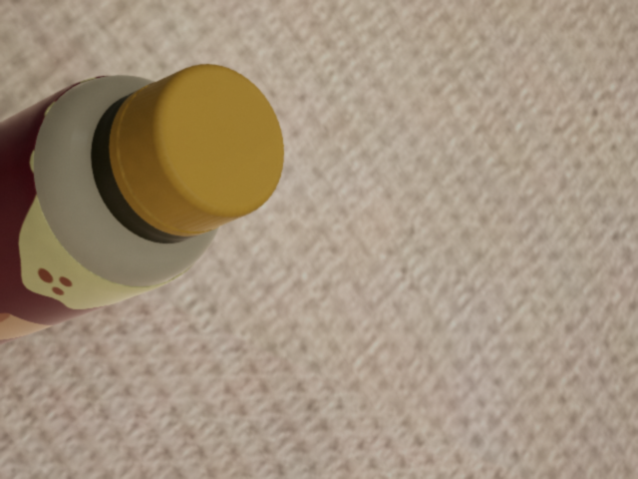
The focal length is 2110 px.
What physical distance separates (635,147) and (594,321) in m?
0.080

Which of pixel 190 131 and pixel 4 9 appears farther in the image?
pixel 4 9

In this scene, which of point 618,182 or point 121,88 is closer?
point 121,88

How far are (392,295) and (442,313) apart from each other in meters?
0.023

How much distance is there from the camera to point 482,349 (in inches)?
30.43

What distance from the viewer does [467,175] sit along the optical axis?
787mm

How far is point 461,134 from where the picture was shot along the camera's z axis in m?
0.790

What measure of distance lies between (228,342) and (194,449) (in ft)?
0.129

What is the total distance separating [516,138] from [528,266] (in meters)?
0.050

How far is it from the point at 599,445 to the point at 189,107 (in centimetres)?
34.8

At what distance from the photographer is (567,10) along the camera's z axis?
2.756ft

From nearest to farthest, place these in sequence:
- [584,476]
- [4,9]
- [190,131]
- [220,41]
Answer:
1. [190,131]
2. [4,9]
3. [220,41]
4. [584,476]

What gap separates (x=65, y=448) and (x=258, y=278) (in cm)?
9.8

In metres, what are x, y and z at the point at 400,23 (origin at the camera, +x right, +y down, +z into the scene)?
(0.030, -0.080, 0.783)

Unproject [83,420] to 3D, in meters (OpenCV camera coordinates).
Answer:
(-0.074, 0.057, 0.664)

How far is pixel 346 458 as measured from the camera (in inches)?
28.48

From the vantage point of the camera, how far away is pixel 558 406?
79.0 centimetres

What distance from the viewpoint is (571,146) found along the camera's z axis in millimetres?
825

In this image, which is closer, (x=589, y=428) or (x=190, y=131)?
(x=190, y=131)

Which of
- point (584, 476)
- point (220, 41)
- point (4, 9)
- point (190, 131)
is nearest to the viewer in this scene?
point (190, 131)

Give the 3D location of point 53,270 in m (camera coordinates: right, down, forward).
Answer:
(-0.066, 0.008, 0.528)

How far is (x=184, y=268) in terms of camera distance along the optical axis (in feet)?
1.749

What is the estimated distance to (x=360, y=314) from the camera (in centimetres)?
74.1
